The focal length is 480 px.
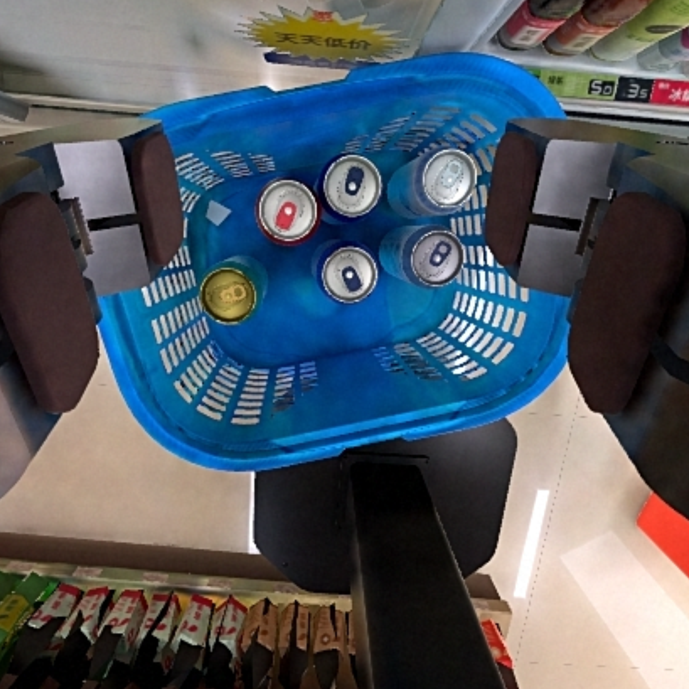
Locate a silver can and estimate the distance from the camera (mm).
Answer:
[420,196], 491 mm

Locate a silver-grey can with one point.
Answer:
[440, 256]

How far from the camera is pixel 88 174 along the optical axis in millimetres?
100

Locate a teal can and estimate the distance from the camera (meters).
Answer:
(221, 299), 0.477 meters

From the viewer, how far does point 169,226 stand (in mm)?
126

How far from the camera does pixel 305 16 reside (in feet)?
1.101

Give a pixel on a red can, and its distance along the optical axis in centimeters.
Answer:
(280, 221), 46.7 centimeters

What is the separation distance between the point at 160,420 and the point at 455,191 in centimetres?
35.7

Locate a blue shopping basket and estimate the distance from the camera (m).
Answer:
(240, 120), 0.381 m

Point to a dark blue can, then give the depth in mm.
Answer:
(349, 189), 468 mm

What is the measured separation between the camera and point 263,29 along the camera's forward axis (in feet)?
1.192

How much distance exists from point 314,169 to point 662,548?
1.248 m

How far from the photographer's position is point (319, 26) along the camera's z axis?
0.351 metres

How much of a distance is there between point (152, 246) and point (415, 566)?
2.127 feet

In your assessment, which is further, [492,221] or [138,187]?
[492,221]

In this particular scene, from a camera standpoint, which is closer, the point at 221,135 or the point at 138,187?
the point at 138,187

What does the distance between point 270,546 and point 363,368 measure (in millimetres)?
591

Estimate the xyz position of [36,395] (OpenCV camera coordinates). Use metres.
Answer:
(-0.042, 0.007, 0.064)

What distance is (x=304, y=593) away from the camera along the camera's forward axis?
113.8 cm

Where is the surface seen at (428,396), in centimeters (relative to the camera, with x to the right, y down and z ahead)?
(8.3, 5.3, 47.7)

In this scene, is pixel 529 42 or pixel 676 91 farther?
pixel 676 91

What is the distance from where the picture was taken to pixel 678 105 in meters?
0.675

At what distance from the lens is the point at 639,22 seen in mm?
544
